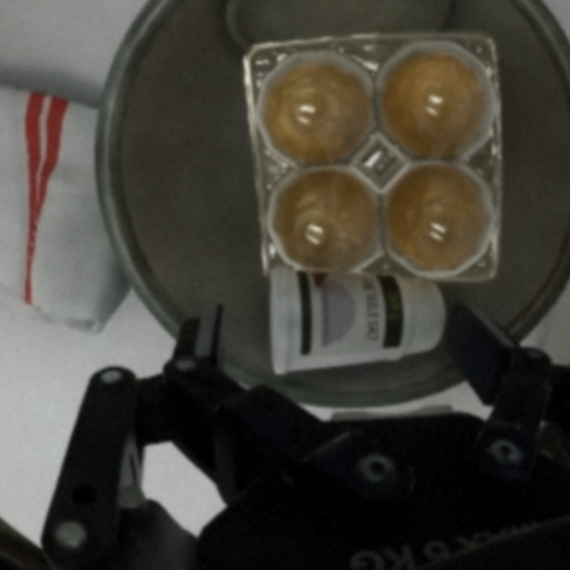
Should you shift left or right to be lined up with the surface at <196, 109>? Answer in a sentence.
That's left.
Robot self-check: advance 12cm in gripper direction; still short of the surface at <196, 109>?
No
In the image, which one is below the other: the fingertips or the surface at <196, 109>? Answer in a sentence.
The fingertips appear below the surface at <196, 109> in the image.
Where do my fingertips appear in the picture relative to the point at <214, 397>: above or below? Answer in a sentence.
The fingertips appear above the point at <214, 397> in the picture.
